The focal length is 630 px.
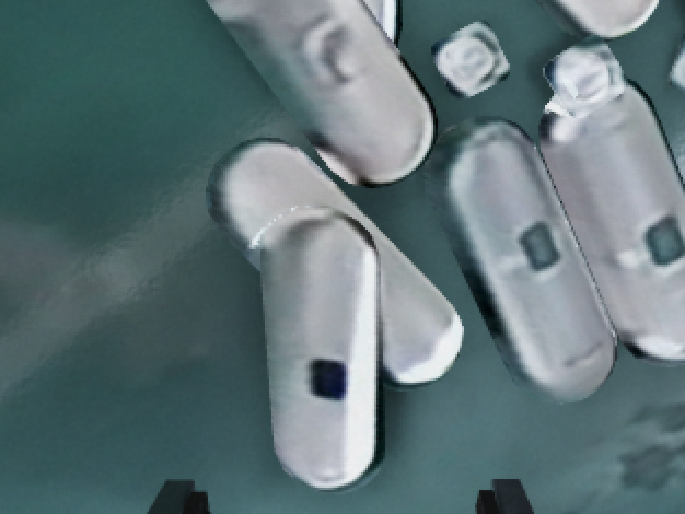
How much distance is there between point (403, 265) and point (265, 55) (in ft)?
0.137

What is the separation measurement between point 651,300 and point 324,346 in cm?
5.5

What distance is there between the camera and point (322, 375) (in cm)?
10.9

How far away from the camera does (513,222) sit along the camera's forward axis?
4.04 inches

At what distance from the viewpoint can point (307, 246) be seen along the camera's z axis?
3.98 inches

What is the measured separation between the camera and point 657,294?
0.346ft

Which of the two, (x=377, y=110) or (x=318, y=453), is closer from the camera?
(x=377, y=110)

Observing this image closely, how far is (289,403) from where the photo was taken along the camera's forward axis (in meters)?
0.114

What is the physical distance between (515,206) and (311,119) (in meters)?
0.036

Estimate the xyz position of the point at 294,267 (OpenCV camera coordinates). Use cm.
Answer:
(-0.8, 0.1, 10.3)

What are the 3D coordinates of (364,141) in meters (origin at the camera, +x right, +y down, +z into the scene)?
(0.003, -0.018, 0.097)

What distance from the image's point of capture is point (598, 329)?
0.359 feet

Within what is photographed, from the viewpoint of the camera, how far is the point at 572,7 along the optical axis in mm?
93

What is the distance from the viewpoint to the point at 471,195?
0.102 meters

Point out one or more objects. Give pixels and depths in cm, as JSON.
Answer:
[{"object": "oval cover", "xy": [314, 425], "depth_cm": 11.4}]
